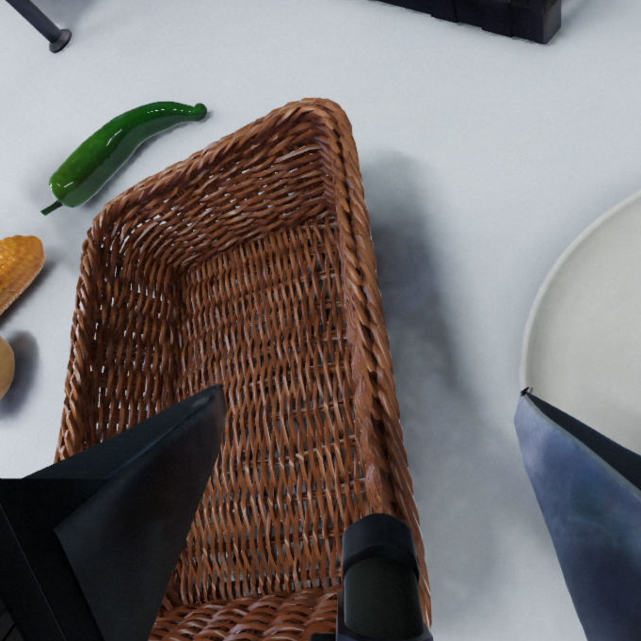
Question: So which is further, the brown wicker basket at pixel <283, 614> or the green vegetable at pixel <113, 151>? Answer in JSON.
Answer: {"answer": "green vegetable"}

Question: Measure the straight-line distance from the green vegetable at pixel <113, 151> to the brown wicker basket at pixel <283, 614>. I need it in inches. Answer in JSON.
Answer: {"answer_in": 15.9}

Question: Point <280, 346> is how far from the camera (inches)? Answer in JSON.
Answer: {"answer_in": 10.5}

Question: I want the depth gap: how far behind point <91, 203> is point <13, 70> (inches)? Answer in JSON.
Answer: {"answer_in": 8.1}

Question: is point <433, 186> further away than 20 inches from cam
Answer in JSON.
Answer: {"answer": false}

Question: between point <185, 367> and point <149, 163> which is further from camera
Answer in JSON.
Answer: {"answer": "point <149, 163>"}

